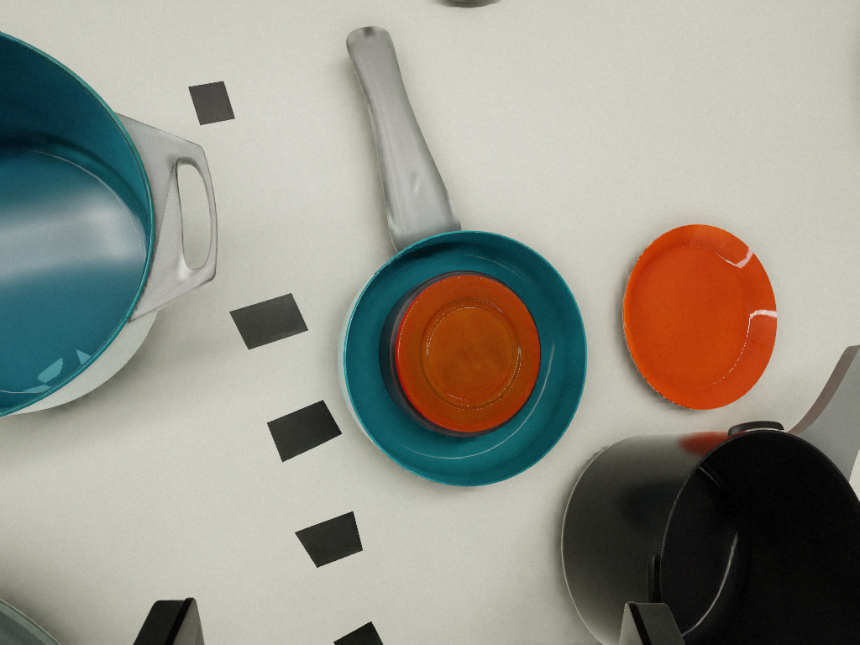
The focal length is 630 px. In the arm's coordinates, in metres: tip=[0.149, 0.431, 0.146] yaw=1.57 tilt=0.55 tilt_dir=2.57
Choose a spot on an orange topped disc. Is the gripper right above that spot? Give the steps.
Orange topped disc: pixel (484, 368)
Spot straight below the gripper: (307, 468)
Offset right in the picture ≈ 0.073 m
Offset up in the picture ≈ 0.044 m
Picture right, in the arm's axes = (cos(yaw), sin(yaw)) = (cos(1.57), sin(1.57)) = (0.001, 1.000)
Picture up, in the arm's axes = (-sin(yaw), cos(yaw)) = (-1.000, 0.001)
Move = offset right * picture right + offset up * picture up = 0.073 * (0.001, 1.000) + 0.044 * (-1.000, 0.001) = (-0.044, 0.073) m
Goal = tip + move = (0.149, 0.431) + (-0.044, 0.073) = (0.105, 0.504) m
Length of the move = sqrt((-0.044)^2 + 0.073^2) = 0.085 m
Lined up (within 0.02 m)? 0.085 >= 0.02, so no
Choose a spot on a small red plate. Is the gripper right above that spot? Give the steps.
Small red plate: pixel (714, 329)
Spot straight below the gripper: (307, 468)
Offset right in the picture ≈ 0.221 m
Offset up in the picture ≈ 0.065 m
Picture right, in the arm's axes = (cos(yaw), sin(yaw)) = (cos(1.57), sin(1.57)) = (0.001, 1.000)
Picture up, in the arm's axes = (-sin(yaw), cos(yaw)) = (-1.000, 0.001)
Move = offset right * picture right + offset up * picture up = 0.221 * (0.001, 1.000) + 0.065 * (-1.000, 0.001) = (-0.065, 0.221) m
Goal = tip + move = (0.149, 0.431) + (-0.065, 0.221) = (0.084, 0.652) m
Length of the move = sqrt((-0.065)^2 + 0.221^2) = 0.230 m
Lined up (within 0.02 m)? 0.230 >= 0.02, so no
